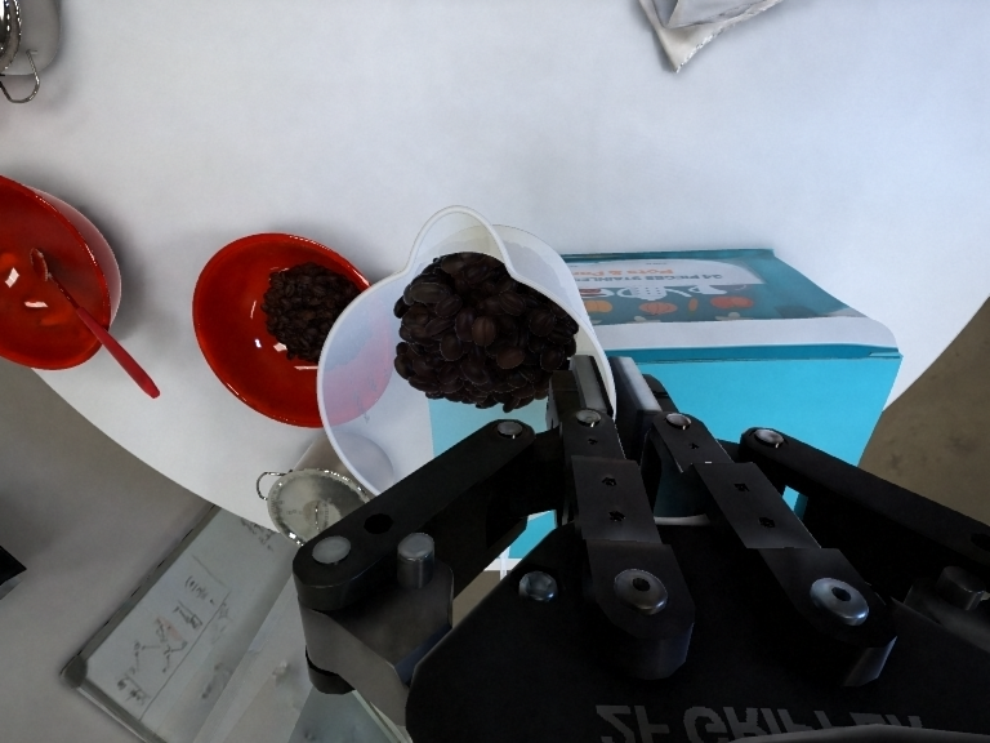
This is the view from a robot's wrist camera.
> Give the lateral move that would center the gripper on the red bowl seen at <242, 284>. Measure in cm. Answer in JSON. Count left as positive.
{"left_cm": 23.8}
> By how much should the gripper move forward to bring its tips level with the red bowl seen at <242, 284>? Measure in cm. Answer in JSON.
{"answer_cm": 28.5}
